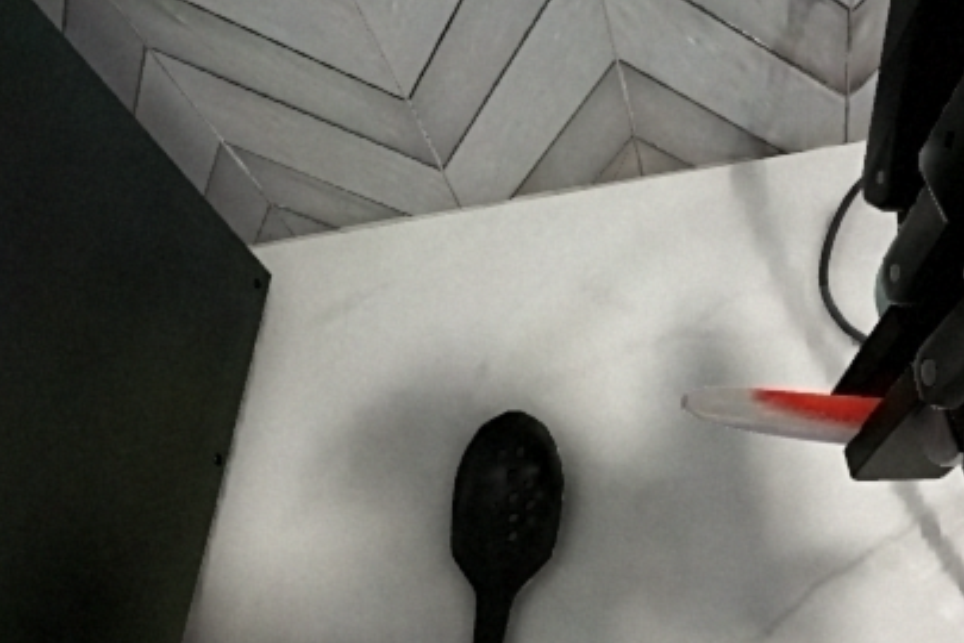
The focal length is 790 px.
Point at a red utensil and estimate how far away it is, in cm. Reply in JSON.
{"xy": [760, 403], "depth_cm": 16.0}
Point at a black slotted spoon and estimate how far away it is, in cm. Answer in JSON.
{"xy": [482, 544], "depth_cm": 46.5}
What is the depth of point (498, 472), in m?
0.48
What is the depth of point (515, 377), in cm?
53.2
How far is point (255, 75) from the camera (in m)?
0.54
